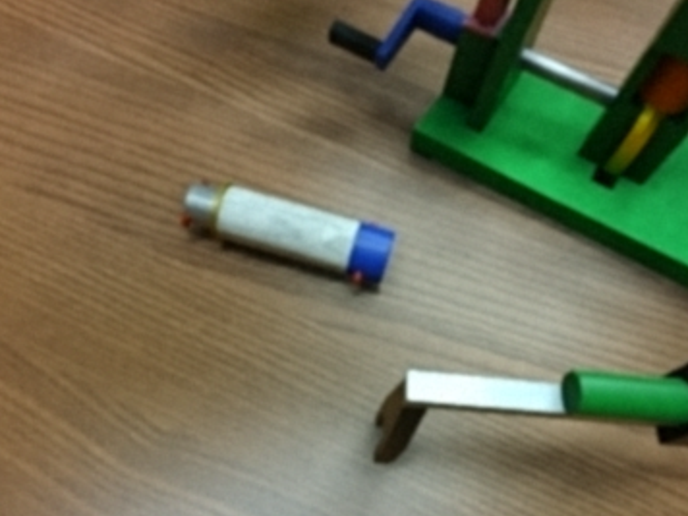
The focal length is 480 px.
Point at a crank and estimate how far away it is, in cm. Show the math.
Location: (451, 24)
Opposite edges: (346, 50), (461, 11)
Span in the image = √((461 - 346)² + (50 - 11)²) = 121 px
Actual span ≈ 7.3 cm
Depth = focal length · actual span / span in the image = 480 · 7.3 / 121 = 29.0 cm
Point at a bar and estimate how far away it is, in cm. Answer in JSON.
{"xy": [685, 393], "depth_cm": 15.0}
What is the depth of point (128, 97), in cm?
31.7
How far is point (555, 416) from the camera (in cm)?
16.1
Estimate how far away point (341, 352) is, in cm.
24.9
